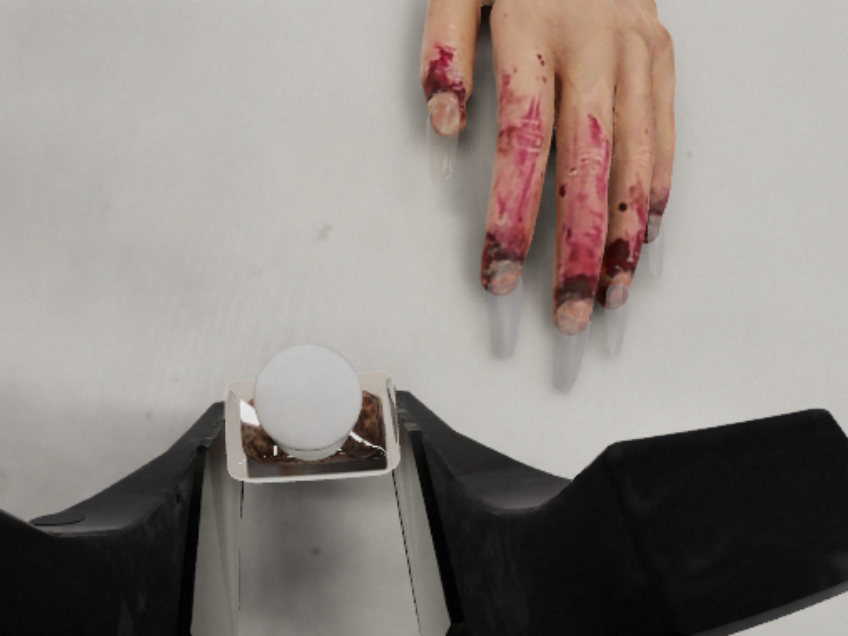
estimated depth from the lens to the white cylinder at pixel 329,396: 8.9 centimeters
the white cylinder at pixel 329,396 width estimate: 1.6 centimeters
